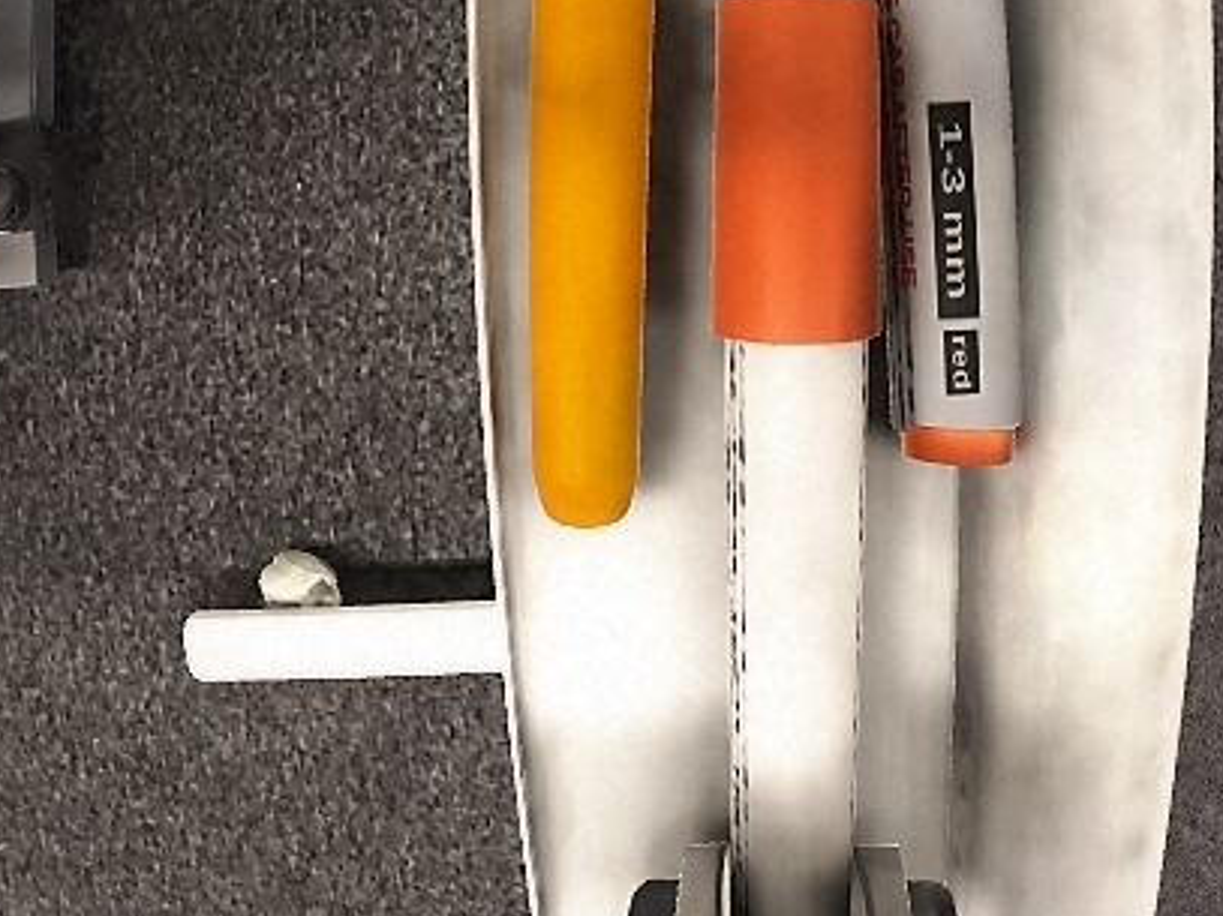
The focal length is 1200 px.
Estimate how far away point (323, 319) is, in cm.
88.9
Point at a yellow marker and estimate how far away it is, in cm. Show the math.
Location: (584, 382)
Endpoints: (529, 102), (648, 107)
Apparent span = √((648 − 529)² + (107 − 102)²) = 119 px
Actual span ≈ 1.4 cm
Distance = focal length × actual span / apparent span = 1200 × 1.4 / 119 = 14.1 cm
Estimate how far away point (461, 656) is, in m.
0.848
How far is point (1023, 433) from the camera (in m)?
0.158
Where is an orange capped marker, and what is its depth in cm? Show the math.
Location: (806, 698)
Endpoints: (727, 666), (859, 666)
Apparent span = 859 − 727 = 132 px
Actual span ≈ 1.7 cm
Distance = focal length × actual span / apparent span = 1200 × 1.7 / 132 = 15.5 cm
